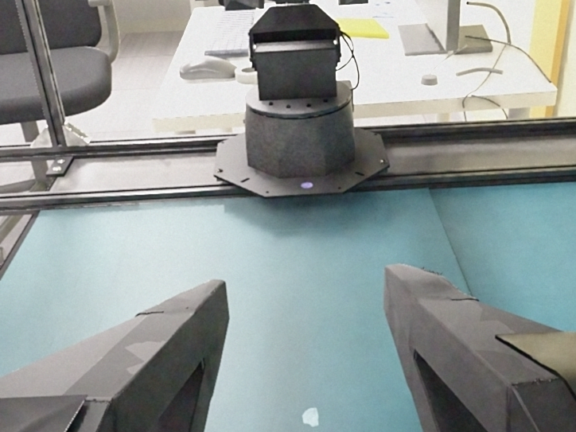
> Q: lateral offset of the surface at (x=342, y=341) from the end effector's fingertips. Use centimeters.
Maybe 4.1 centimeters to the right.
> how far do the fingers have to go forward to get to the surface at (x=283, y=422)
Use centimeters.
Around 24.7 centimeters to go.
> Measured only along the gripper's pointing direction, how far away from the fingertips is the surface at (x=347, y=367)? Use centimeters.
Around 30.4 centimeters to go.
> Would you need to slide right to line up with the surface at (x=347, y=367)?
yes
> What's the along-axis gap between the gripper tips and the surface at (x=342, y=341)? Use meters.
0.336 meters more.
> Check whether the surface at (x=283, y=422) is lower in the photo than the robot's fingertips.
Yes.
